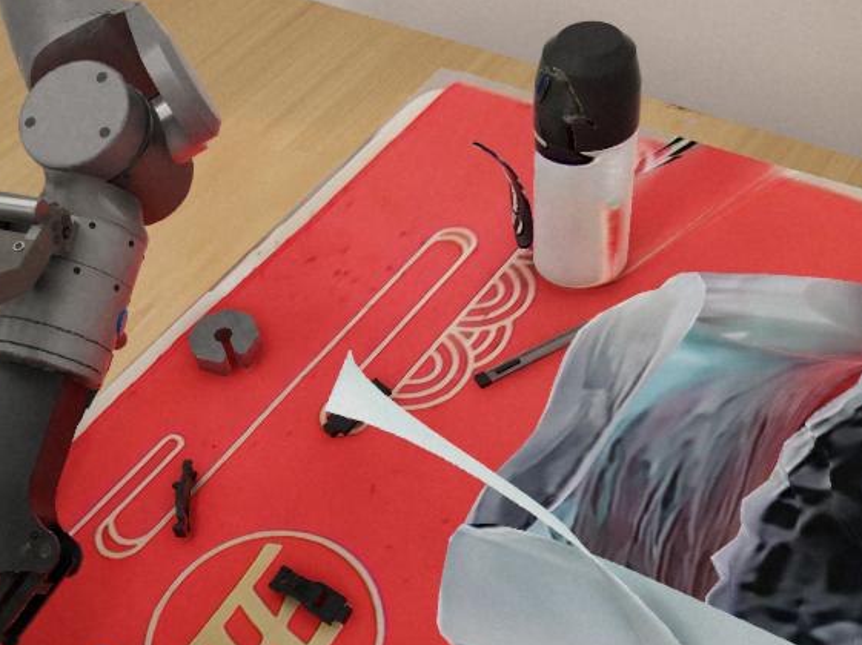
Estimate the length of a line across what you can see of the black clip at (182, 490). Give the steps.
Actual span ~ 5.4 cm
Opposite edges: (177, 537), (187, 459)
Span in pixels = sqrt((187 - 177)**2 + (537 - 459)**2) = 79 px
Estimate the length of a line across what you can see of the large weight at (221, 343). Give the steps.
Actual span ~ 4.9 cm
Opposite edges: (193, 354), (257, 330)
Span in pixels = sqrt((257 - 193)**2 + (354 - 330)**2) = 68 px
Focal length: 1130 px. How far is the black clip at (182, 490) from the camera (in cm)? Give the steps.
Depth = focal length * actual span / span in pixels = 1130 * 5.4 / 79 = 77.2 cm
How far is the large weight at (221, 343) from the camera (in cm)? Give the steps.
Depth = focal length * actual span / span in pixels = 1130 * 4.9 / 68 = 81.4 cm
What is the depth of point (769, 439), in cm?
67.0
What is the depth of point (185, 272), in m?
2.075
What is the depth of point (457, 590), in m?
0.416
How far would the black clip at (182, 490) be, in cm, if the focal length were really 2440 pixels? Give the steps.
Depth = focal length * actual span / span in pixels = 2440 * 5.4 / 79 = 166.8 cm
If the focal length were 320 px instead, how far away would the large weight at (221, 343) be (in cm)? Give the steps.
Depth = focal length * actual span / span in pixels = 320 * 4.9 / 68 = 23.1 cm
